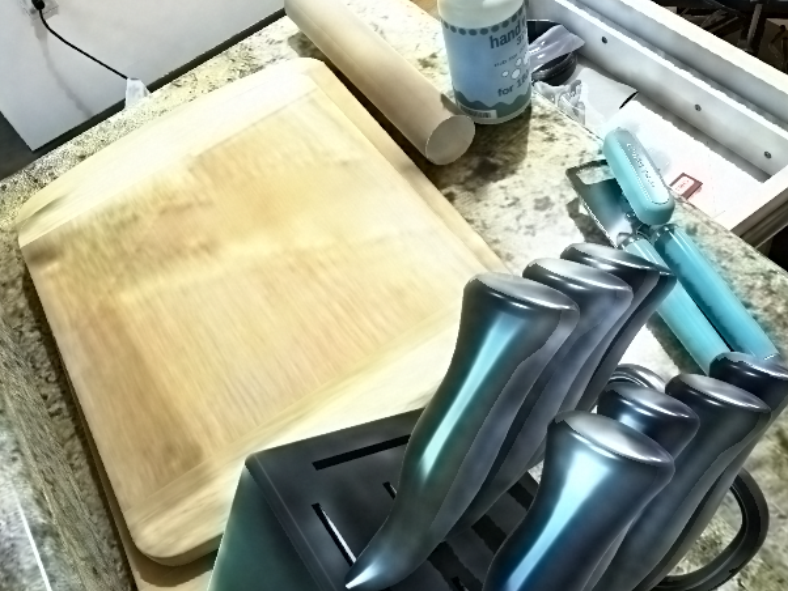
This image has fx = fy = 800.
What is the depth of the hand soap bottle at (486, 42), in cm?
63.6
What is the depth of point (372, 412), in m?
0.51
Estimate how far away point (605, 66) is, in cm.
87.8
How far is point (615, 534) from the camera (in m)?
0.18
